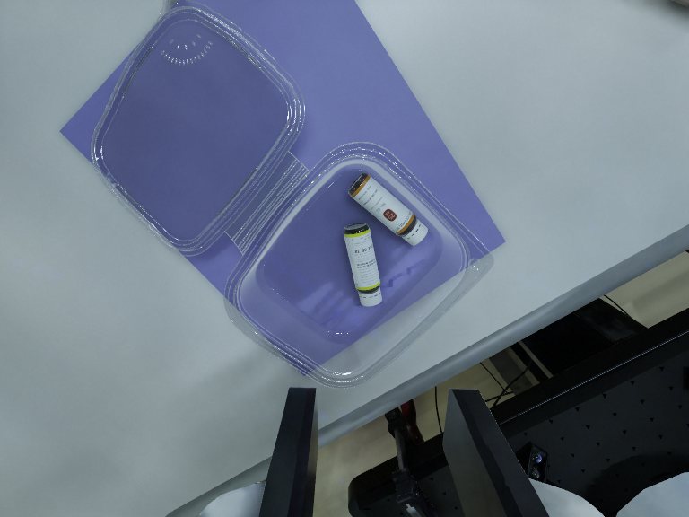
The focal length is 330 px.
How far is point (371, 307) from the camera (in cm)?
34.4
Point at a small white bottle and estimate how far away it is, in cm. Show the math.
Location: (360, 261)
Edges: (354, 223), (370, 292)
Apparent size = sqrt((370 - 354)^2 + (292 - 223)^2) = 71 px
Real size ≈ 6.6 cm
Distance from the camera = focal length * real size / apparent size = 330 * 6.6 / 71 = 30.7 cm
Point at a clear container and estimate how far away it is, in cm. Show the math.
Location: (219, 109)
Edges: (129, 58), (416, 340)
Apparent size = sqrt((416 - 129)^2 + (340 - 58)^2) = 402 px
Real size ≈ 33.1 cm
Distance from the camera = focal length * real size / apparent size = 330 * 33.1 / 402 = 27.2 cm
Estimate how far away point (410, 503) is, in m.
0.353
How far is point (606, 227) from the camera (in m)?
0.320
